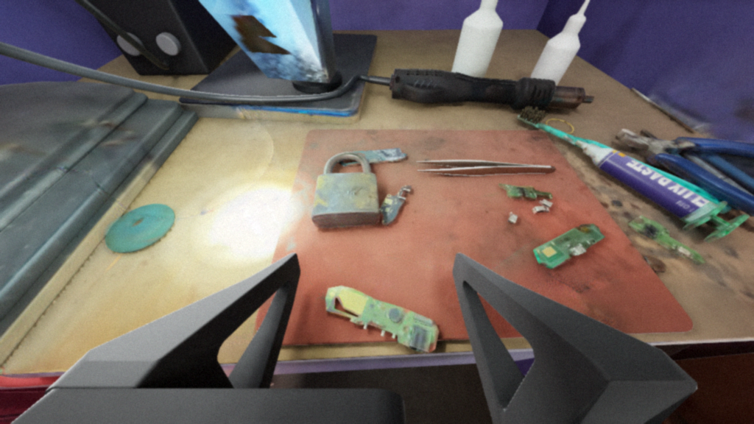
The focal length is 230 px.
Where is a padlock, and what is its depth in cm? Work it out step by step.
Location: (341, 191)
Opposite edges: (315, 191), (377, 187)
Size in pixels = √((377 - 315)² + (191 - 187)²) = 62 px
True size ≈ 4.5 cm
Depth = focal length · true size / size in pixels = 230 · 4.5 / 62 = 16.7 cm
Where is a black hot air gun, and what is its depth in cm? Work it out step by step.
Location: (543, 89)
Opposite edges: (368, 81), (594, 98)
Size in pixels = √((594 - 368)² + (98 - 81)²) = 227 px
True size ≈ 25.6 cm
Depth = focal length · true size / size in pixels = 230 · 25.6 / 227 = 25.9 cm
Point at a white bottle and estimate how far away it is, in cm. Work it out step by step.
Location: (556, 53)
Opposite edges: (543, 49), (570, 63)
Size in pixels = √((570 - 543)² + (63 - 49)²) = 30 px
True size ≈ 3.4 cm
Depth = focal length · true size / size in pixels = 230 · 3.4 / 30 = 26.1 cm
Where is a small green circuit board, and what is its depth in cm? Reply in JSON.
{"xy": [671, 244], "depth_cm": 15.9}
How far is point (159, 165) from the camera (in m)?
0.204
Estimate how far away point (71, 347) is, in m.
0.121
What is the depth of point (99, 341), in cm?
12.3
